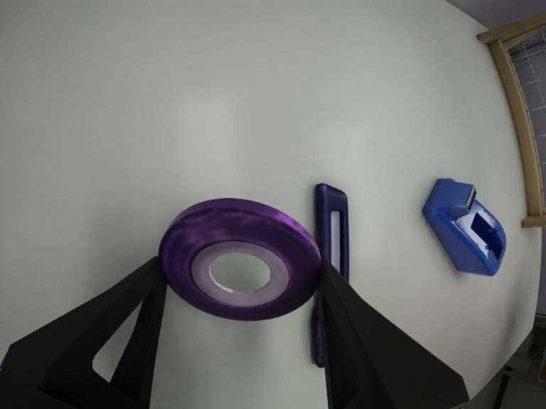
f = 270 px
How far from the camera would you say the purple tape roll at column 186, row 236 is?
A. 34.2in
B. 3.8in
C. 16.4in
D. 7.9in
B
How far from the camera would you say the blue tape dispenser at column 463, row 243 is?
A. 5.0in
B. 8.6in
B
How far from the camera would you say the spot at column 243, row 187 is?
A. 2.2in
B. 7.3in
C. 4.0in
B
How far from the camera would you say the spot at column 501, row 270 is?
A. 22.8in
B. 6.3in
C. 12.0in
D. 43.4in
C
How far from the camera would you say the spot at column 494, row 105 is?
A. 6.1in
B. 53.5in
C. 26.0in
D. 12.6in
D
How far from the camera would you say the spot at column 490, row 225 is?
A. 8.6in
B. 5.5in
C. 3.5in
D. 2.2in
A
